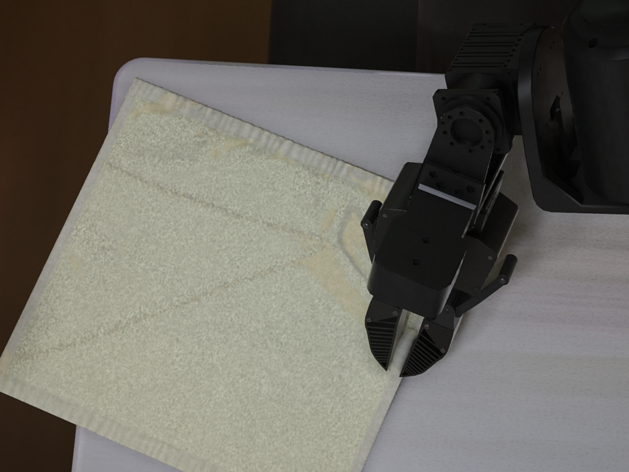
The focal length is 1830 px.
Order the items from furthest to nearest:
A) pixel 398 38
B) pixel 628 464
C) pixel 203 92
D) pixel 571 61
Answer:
pixel 398 38
pixel 203 92
pixel 628 464
pixel 571 61

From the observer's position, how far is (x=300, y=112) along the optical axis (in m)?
1.348

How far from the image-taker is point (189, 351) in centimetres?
130.1

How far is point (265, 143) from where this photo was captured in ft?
4.394

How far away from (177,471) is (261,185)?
0.215 metres

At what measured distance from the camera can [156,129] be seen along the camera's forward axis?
4.411 feet

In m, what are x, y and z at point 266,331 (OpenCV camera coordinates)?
(-0.034, 0.068, 1.303)

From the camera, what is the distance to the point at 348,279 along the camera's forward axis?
1.308 meters

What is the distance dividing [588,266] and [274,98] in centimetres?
26.1

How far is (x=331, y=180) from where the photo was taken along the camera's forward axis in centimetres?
132.9

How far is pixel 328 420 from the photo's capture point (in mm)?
1285

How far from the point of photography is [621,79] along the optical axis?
41.00 inches

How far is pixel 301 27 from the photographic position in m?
1.786

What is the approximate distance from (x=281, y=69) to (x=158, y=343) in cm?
22.5

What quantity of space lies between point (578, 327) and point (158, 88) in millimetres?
354

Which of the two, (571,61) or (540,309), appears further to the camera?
(540,309)

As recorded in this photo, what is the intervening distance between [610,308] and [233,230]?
276 mm

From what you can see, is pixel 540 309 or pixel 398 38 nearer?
pixel 540 309

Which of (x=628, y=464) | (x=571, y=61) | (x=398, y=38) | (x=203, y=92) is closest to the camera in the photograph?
(x=571, y=61)

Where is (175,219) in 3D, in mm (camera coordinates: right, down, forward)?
(-101, -12, 1326)

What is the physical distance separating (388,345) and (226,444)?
0.136 meters

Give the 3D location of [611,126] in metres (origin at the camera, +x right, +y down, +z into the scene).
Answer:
(0.173, -0.064, 1.062)

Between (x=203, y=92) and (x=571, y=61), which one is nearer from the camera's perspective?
(x=571, y=61)
